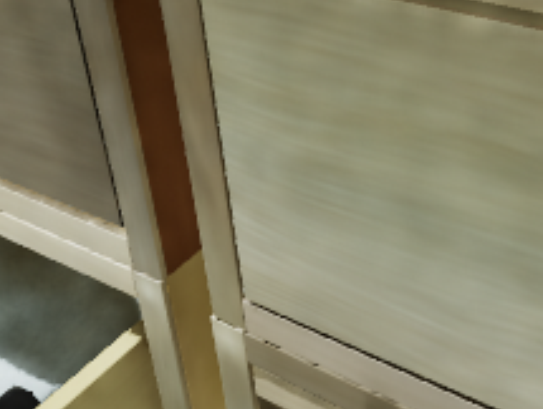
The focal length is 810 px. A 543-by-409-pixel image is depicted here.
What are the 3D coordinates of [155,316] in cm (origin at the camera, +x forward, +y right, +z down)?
(45.0, -5.8, 5.7)

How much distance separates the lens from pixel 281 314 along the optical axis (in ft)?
1.192

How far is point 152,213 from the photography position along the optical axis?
15.99 inches

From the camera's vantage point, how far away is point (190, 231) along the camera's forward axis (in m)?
0.434

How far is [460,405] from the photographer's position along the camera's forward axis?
32.0cm

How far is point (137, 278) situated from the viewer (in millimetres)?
441

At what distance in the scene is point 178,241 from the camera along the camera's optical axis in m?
0.428

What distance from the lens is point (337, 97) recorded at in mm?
274

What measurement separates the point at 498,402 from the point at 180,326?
0.200m

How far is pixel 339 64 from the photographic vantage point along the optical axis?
0.265 meters

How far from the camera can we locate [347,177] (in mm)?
292

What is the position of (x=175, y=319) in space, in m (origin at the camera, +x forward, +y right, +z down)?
(0.449, -0.048, 0.059)

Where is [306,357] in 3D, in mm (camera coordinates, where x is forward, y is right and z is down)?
(370, 17, 67)
